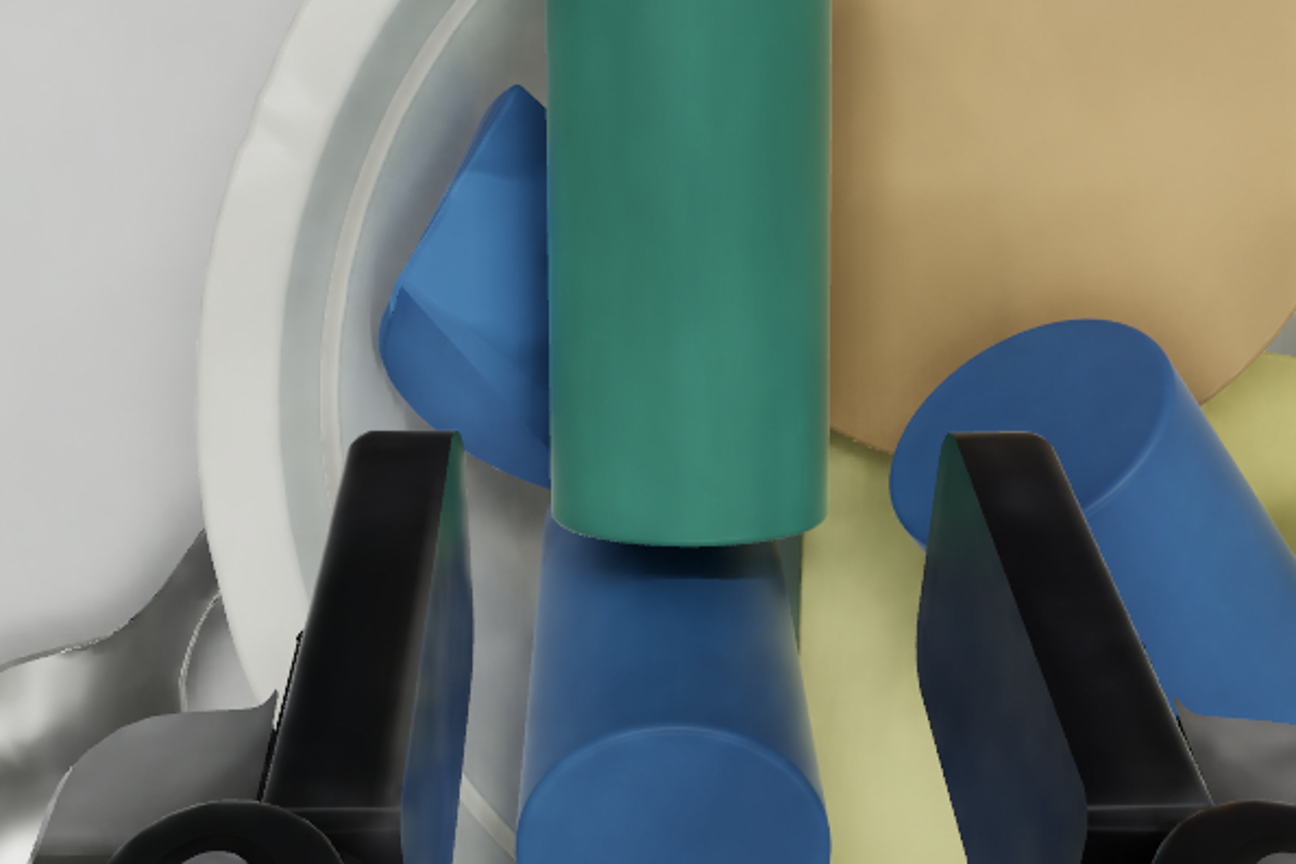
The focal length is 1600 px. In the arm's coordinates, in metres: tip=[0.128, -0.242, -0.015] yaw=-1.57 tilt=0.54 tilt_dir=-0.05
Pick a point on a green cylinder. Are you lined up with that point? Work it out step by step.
Green cylinder: pixel (650, 81)
Spot straight below the gripper: (655, 491)
Offset right in the picture ≈ -0.001 m
Offset up in the picture ≈ 0.039 m
Picture right, in the arm's axes = (cos(yaw), sin(yaw)) = (cos(-1.57), sin(-1.57)) = (0.001, -1.000)
Picture up, in the arm's axes = (-sin(yaw), cos(yaw)) = (1.000, 0.001)
Move = offset right · picture right + offset up · picture up = -0.001 · (0.001, -1.000) + 0.039 · (1.000, 0.001) = (0.039, 0.001) m
Goal = tip + move = (0.128, -0.242) + (0.039, 0.001) = (0.167, -0.241) m
Distance to move = √(0.039² + 0.001²) = 0.039 m
Lined up (within 0.02 m)? 0.039 ≥ 0.02, so no
